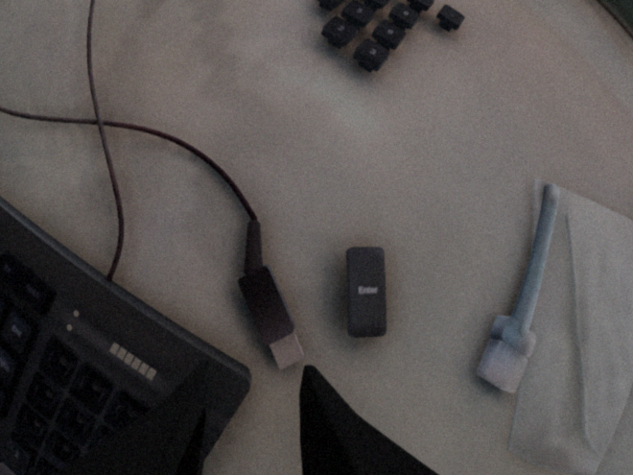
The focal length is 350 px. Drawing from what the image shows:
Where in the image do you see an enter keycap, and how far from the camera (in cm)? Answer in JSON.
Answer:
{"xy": [368, 276], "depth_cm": 14.5}

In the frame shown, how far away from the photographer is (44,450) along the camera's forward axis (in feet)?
0.341

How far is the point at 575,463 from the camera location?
0.496ft

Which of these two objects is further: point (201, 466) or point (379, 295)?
point (379, 295)

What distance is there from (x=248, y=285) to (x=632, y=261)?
260 mm

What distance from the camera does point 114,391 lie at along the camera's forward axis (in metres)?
0.114

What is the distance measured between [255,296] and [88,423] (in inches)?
3.61

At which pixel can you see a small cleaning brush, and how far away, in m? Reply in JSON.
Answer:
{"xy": [493, 367], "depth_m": 0.149}

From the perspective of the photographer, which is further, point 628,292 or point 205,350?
point 628,292

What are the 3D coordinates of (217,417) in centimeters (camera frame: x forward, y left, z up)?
(11.8, 3.6, -6.8)

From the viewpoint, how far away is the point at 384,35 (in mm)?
175

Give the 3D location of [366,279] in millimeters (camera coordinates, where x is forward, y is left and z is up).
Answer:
(145, -21, -17)

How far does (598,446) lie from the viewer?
0.145m

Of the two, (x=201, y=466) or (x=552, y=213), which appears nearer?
(x=201, y=466)

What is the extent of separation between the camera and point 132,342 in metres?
0.118

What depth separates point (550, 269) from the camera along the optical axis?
171 millimetres

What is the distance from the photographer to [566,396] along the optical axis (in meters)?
0.158

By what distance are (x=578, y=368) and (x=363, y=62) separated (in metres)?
0.211

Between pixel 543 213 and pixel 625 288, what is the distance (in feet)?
0.317
